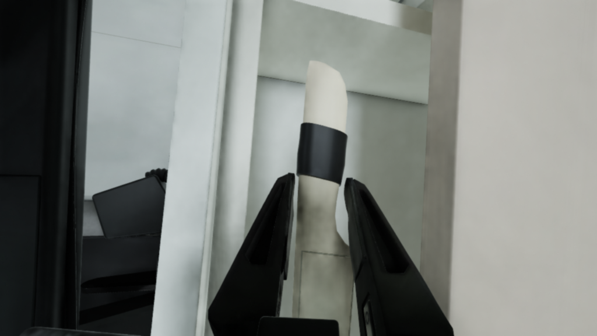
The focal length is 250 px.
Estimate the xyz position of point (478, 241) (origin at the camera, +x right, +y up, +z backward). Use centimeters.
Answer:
(7.6, -3.1, -10.5)

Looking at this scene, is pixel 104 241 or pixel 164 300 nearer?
pixel 164 300

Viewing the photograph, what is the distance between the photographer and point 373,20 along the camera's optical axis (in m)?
0.168

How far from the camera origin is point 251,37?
0.481ft

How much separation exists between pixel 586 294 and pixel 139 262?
0.751 m

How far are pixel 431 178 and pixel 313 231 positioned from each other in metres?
0.059

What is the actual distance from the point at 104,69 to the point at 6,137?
87.5 cm

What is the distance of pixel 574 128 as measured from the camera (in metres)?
0.122

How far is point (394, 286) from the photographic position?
6.9 centimetres

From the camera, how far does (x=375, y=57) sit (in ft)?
0.707

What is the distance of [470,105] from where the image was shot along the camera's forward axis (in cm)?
10.6

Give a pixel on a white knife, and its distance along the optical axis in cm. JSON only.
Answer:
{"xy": [322, 111], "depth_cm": 11.3}

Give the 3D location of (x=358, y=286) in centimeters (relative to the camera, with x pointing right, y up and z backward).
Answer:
(2.1, -4.1, -8.7)

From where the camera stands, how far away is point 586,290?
4.76 inches

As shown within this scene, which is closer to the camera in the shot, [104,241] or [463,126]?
[463,126]

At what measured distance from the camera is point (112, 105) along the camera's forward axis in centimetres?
76.9

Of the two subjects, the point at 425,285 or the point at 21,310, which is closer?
the point at 425,285

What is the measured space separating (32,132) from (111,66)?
87.3 cm
